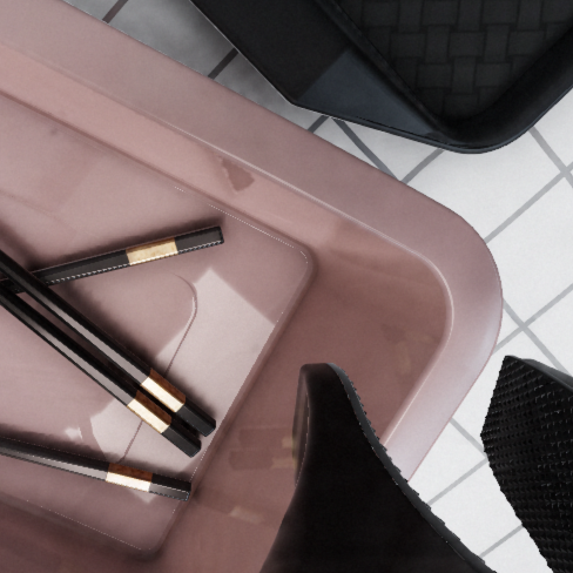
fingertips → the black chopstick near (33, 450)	18 cm
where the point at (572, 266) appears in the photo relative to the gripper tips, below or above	above
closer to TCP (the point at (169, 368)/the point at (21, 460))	the point at (169, 368)
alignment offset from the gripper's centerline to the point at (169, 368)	left by 5 cm, then down by 7 cm
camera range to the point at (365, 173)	14 cm
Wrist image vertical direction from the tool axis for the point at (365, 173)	up
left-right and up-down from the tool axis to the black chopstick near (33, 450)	left by 11 cm, then down by 10 cm
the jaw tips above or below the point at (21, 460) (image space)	above
